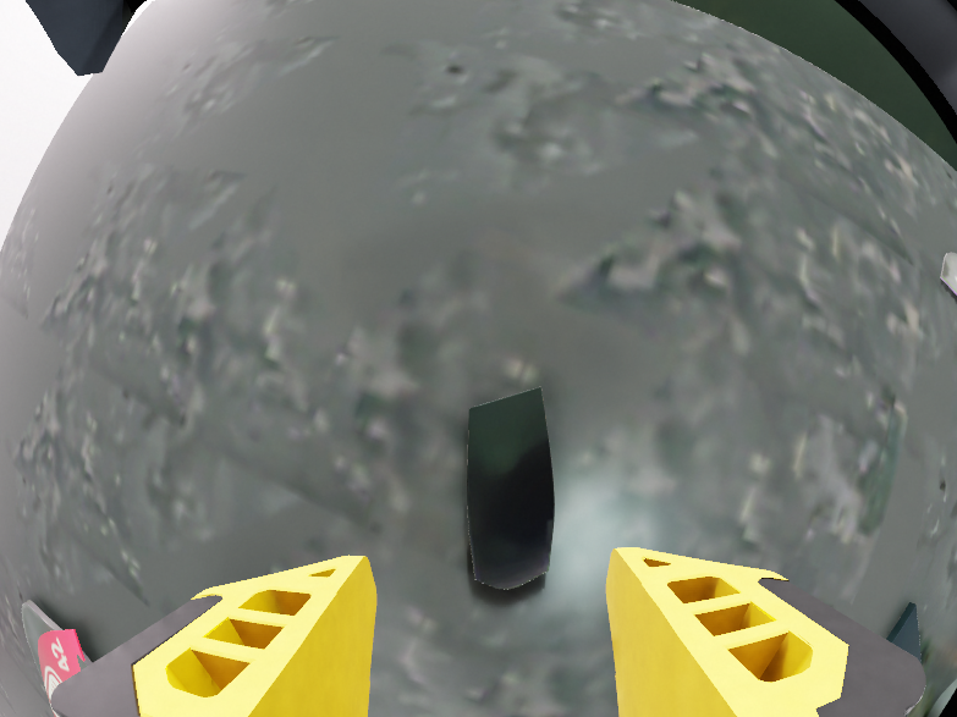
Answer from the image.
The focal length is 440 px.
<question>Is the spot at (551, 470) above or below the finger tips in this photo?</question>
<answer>above</answer>
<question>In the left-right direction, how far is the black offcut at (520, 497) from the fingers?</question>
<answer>0.010 metres right</answer>
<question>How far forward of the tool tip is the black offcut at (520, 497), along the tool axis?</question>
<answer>0.039 metres</answer>
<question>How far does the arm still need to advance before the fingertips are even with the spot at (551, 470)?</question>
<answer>0.042 metres</answer>
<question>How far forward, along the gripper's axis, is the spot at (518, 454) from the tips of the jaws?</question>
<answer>0.045 metres</answer>
